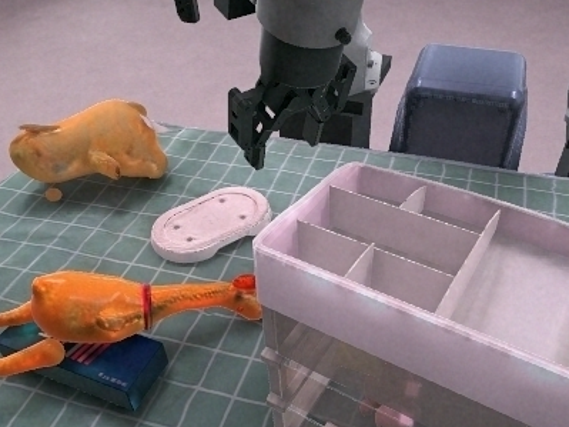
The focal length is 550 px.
Question: the camera and point (150, 333) more than 50 in apart?
Answer: No.

Question: Report the point-to-point distance between point (243, 223) and the yellow-orange animal toy at (44, 150). Use inches. Tell me briefly.
Answer: It's about 11.1 in.

Question: Give me the range from the camera to the white drawers at (385, 317). Use inches. Tell me briefly.
Answer: Depth: 12.0 in.

